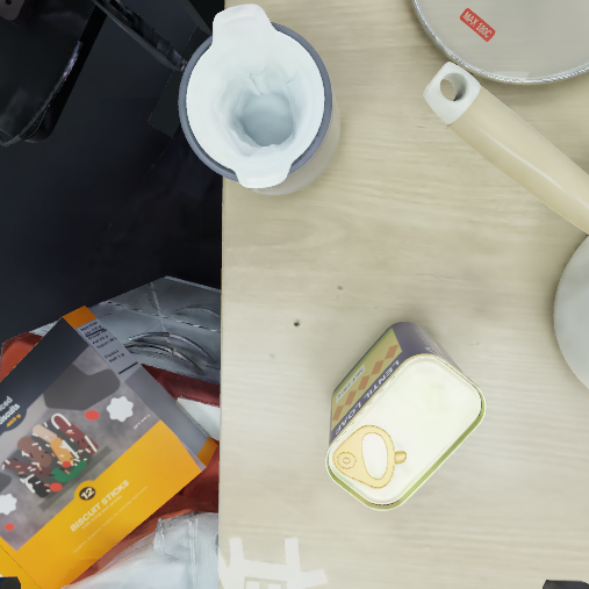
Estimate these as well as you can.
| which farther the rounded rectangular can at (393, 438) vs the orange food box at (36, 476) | The orange food box. |
